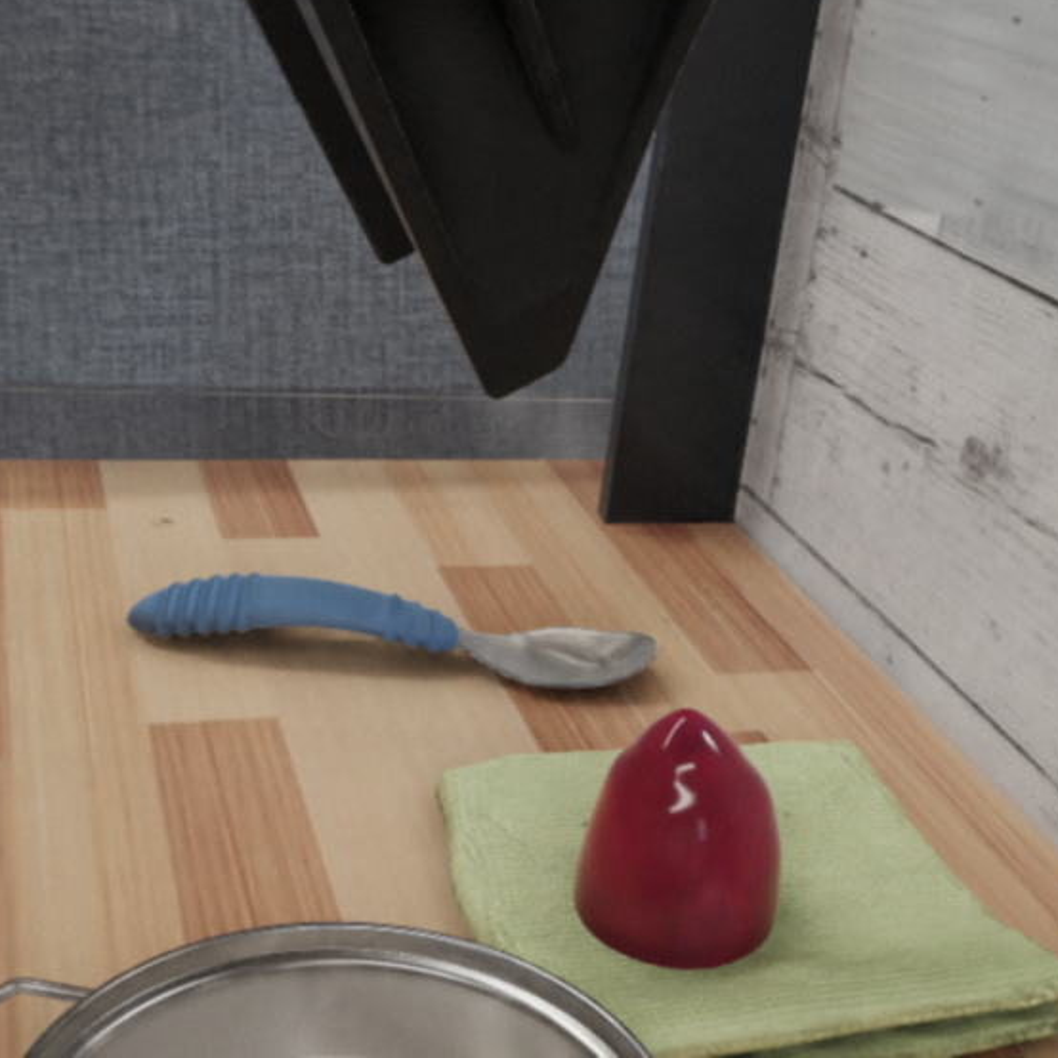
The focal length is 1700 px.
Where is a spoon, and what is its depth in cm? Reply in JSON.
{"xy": [380, 612], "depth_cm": 44.0}
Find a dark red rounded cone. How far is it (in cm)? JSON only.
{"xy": [694, 900], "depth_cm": 32.2}
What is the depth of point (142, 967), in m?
0.27
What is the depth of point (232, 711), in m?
0.41
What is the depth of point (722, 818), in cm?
32.3
